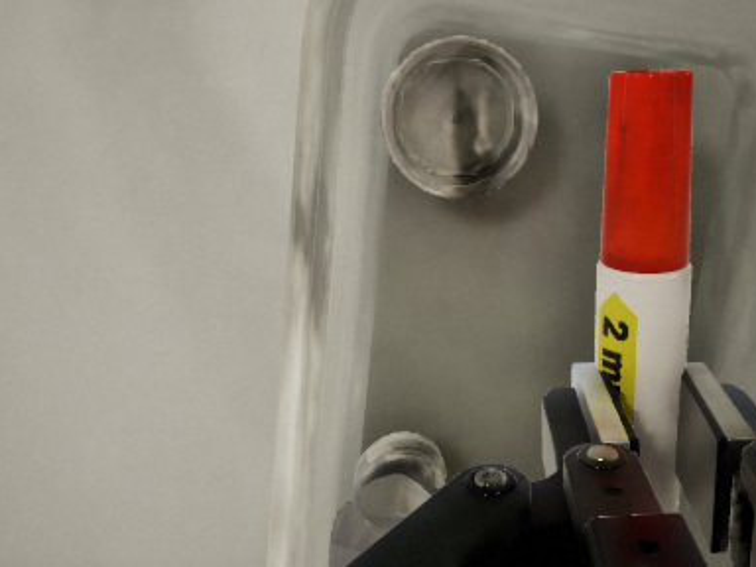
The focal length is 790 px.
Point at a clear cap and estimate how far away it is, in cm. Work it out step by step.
Position in the image: (457, 91)
Edge pixels: (458, 35), (458, 198)
Apparent size = 198 - 35 = 163 px
Physical size ≈ 3.2 cm
Distance = focal length · physical size / apparent size = 790 · 3.2 / 163 = 15.5 cm
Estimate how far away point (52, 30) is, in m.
0.148
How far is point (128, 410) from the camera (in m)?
0.170
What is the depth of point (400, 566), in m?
0.099
